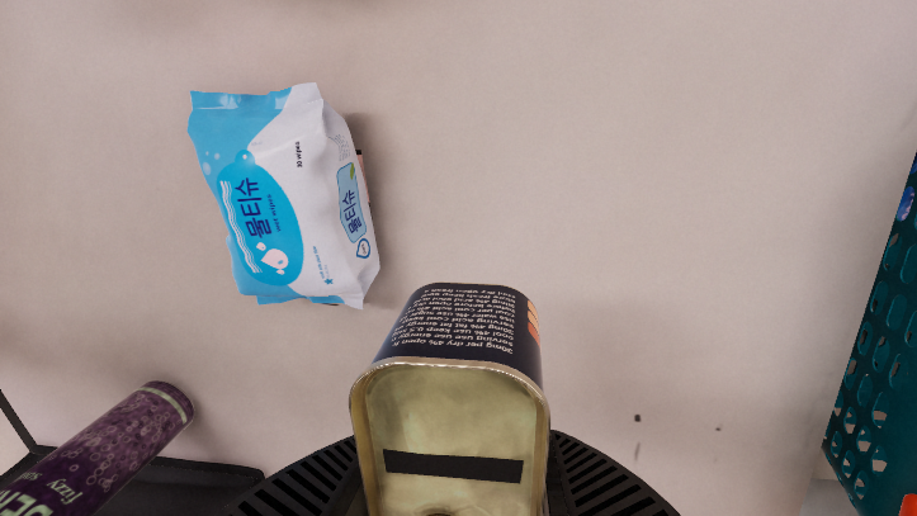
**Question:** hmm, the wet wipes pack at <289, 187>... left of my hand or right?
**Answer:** left

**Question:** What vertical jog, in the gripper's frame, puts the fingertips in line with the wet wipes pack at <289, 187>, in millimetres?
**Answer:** up by 112

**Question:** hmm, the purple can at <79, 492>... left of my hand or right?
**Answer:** left

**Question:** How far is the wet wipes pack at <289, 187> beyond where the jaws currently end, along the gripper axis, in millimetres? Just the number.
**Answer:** 62

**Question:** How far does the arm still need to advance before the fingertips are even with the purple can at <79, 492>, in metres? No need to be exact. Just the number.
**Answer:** 0.13

